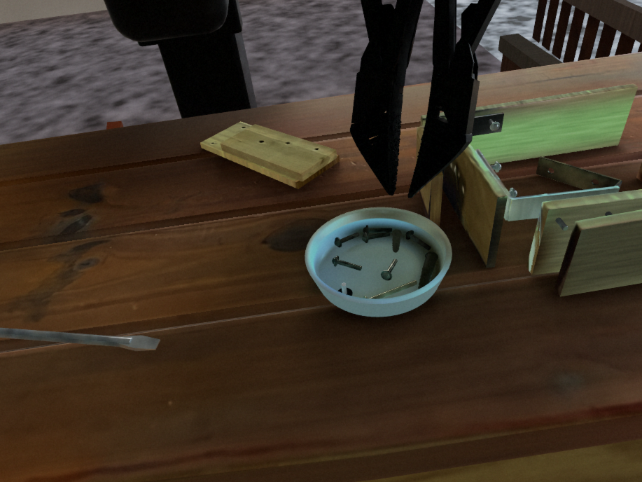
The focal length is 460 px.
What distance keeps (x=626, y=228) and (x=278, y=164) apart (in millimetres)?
288

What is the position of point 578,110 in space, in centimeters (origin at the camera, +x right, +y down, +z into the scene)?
(22.6, -11.4, 40.3)

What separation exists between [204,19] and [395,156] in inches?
21.06

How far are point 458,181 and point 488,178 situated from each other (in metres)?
0.06

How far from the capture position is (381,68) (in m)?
0.28

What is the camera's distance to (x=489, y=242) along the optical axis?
1.025 ft

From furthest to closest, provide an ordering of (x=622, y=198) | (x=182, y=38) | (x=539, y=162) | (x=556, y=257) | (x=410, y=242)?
(x=182, y=38)
(x=539, y=162)
(x=410, y=242)
(x=556, y=257)
(x=622, y=198)

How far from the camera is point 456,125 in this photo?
273 millimetres

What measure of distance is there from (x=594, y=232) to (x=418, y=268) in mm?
112

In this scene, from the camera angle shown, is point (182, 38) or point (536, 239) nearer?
point (536, 239)

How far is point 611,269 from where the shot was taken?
0.941 feet

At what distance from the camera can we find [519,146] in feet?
1.38

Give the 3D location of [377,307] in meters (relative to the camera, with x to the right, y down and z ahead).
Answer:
(0.035, 0.042, 0.289)

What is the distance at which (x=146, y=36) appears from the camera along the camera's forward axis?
0.72 meters

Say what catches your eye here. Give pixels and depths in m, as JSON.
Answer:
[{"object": "light wooden block", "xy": [264, 150], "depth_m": 0.467}, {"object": "metal angle bracket", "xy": [563, 171], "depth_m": 0.388}, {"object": "drilled wooden board", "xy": [214, 140], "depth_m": 0.517}]

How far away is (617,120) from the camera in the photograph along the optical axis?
1.356ft

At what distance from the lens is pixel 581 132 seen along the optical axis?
16.41 inches

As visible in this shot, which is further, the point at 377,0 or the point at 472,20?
the point at 377,0
